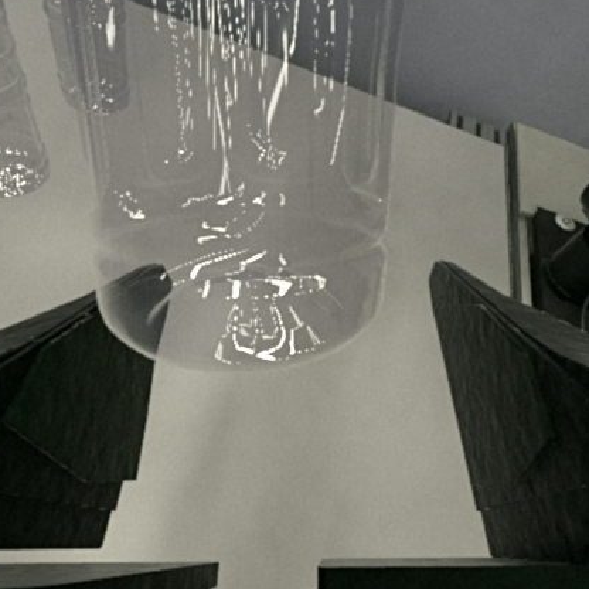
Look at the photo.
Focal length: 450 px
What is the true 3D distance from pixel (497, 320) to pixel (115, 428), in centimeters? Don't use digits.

nine centimetres

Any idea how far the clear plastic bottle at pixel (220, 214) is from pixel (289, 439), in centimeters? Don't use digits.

twenty-eight centimetres

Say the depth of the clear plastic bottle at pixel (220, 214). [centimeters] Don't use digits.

seven centimetres

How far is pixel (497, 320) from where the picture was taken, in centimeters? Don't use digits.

nine centimetres

